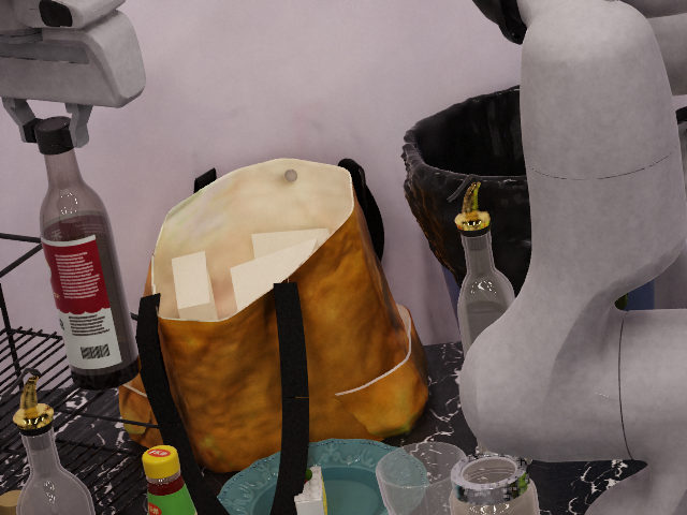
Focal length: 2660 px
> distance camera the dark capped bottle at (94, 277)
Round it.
roughly 2.3 metres
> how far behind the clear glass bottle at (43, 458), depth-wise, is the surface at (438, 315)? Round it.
roughly 0.6 metres
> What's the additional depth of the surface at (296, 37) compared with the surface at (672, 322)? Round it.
roughly 0.8 metres
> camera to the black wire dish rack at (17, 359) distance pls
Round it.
roughly 2.6 metres
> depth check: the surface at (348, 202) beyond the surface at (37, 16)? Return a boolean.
true
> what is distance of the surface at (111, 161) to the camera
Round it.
roughly 2.8 metres
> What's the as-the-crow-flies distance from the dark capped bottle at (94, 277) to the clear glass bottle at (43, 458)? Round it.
roughly 0.2 metres
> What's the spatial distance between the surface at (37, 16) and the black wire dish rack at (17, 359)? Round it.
roughly 0.5 metres
